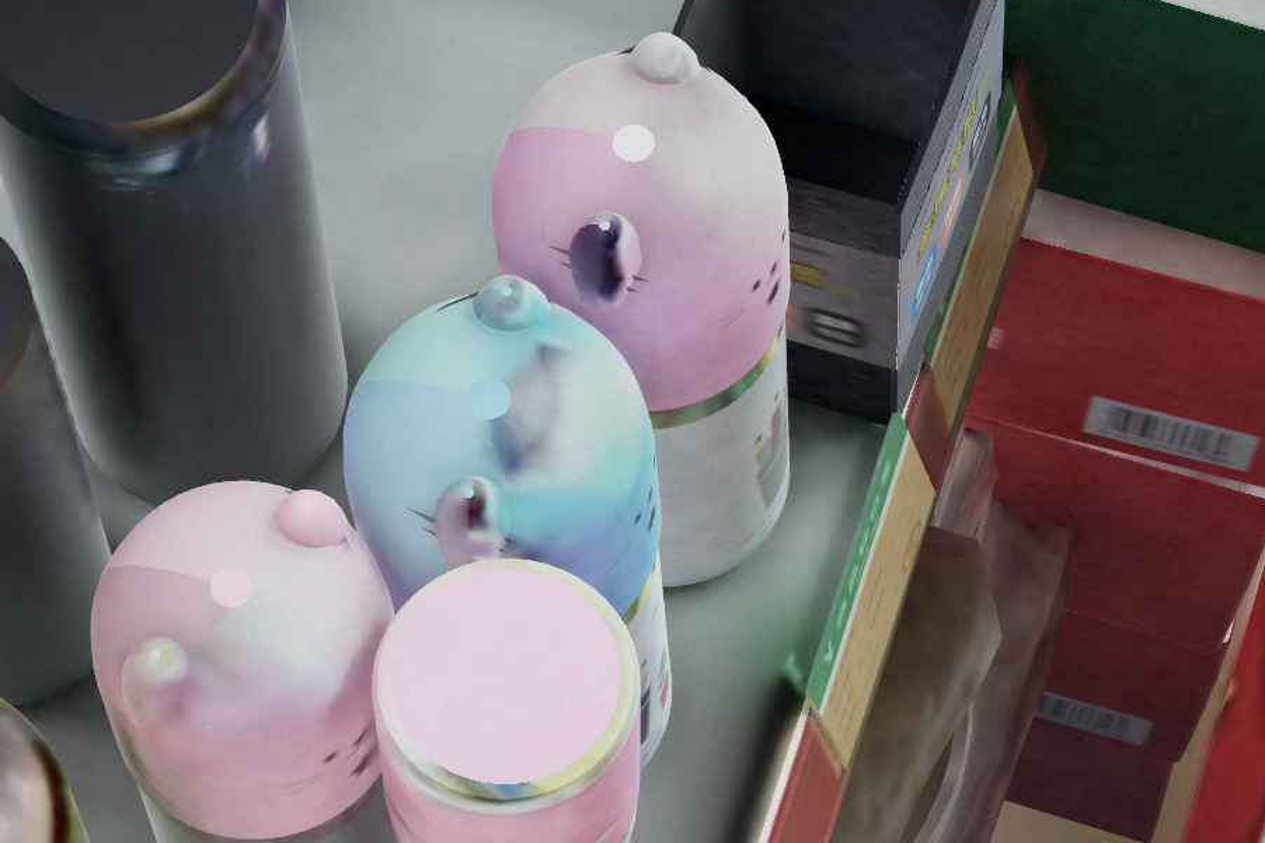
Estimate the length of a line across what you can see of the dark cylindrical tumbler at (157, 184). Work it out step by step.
Real size ≈ 6.1 cm
Edge pixels: (9, 208), (312, 160)
Apparent size = √((312 - 9)² + (208 - 160)²) = 307 px
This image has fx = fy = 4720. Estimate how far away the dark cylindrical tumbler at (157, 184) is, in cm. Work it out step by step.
Depth = focal length × real size / apparent size = 4720 × 6.1 / 307 = 93.8 cm
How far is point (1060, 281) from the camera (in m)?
1.19
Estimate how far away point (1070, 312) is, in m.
1.21
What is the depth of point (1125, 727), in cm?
149.8
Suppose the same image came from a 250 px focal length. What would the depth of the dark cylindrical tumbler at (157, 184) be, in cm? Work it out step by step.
Depth = focal length × real size / apparent size = 250 × 6.1 / 307 = 5.0 cm
